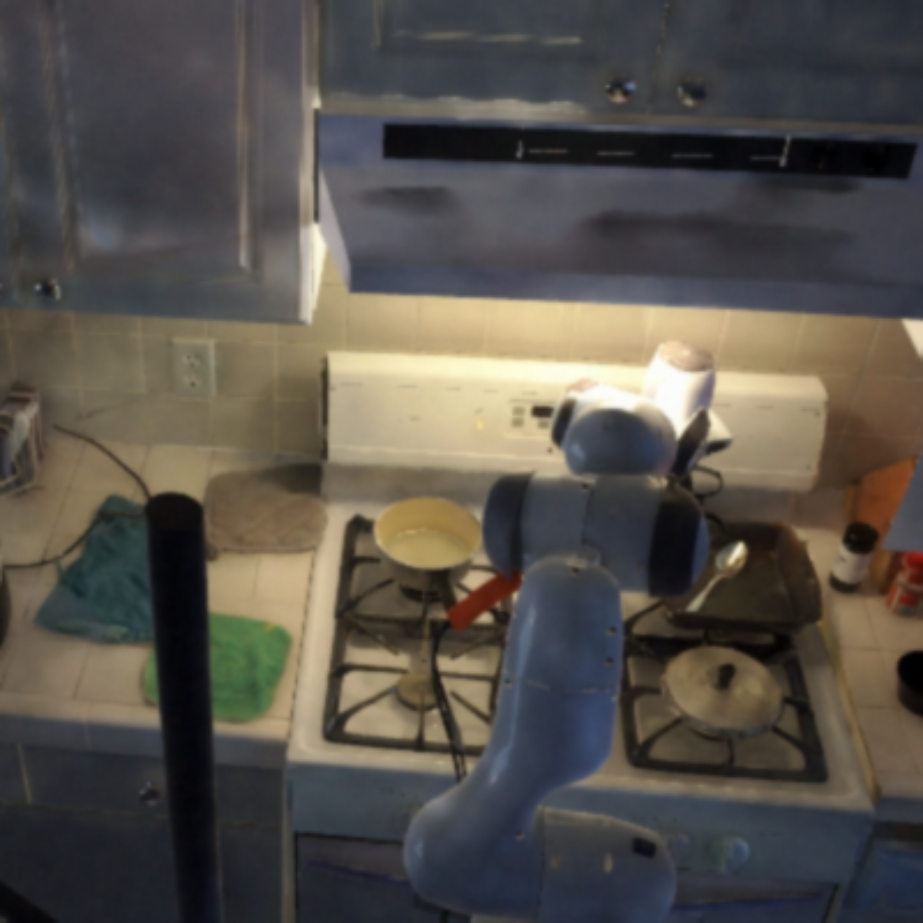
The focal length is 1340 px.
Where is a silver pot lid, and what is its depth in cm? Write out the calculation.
Position in the image: (734, 700)
Endpoints: (662, 692), (782, 692)
Apparent size = 782 - 662 = 120 px
Real size ~ 15.8 cm
Depth = focal length * real size / apparent size = 1340 * 15.8 / 120 = 176.4 cm
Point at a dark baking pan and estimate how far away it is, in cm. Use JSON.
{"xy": [781, 605], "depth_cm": 195.1}
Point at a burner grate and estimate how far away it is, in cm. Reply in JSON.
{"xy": [363, 524], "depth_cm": 212.1}
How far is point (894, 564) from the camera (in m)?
1.960
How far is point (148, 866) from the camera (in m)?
2.023
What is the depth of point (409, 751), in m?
1.785
